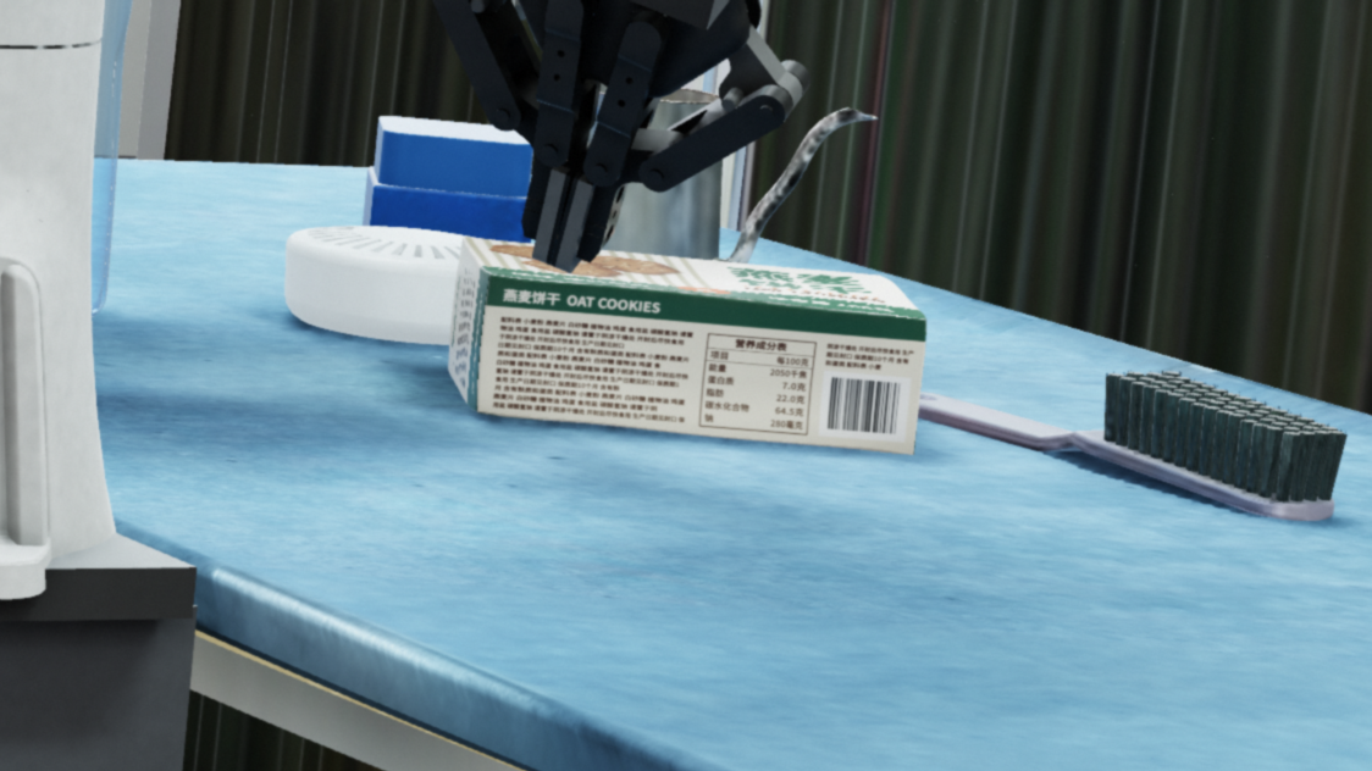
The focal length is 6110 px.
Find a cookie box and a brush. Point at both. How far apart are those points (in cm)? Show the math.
Cookie box: pixel (647, 320), depth ≈ 202.2 cm
Brush: pixel (1195, 426), depth ≈ 200.7 cm
Offset across the image ≈ 18.3 cm
Depth offset = 202.2 - 200.7 = 1.5 cm
Distance = √(offset across the image² + depth offset²) = √(18.3² + 1.5²) = 18.4 cm
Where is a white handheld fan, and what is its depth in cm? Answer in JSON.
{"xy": [369, 278], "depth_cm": 216.8}
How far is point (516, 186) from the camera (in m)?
2.353
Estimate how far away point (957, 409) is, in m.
2.115
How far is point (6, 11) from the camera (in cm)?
160.9
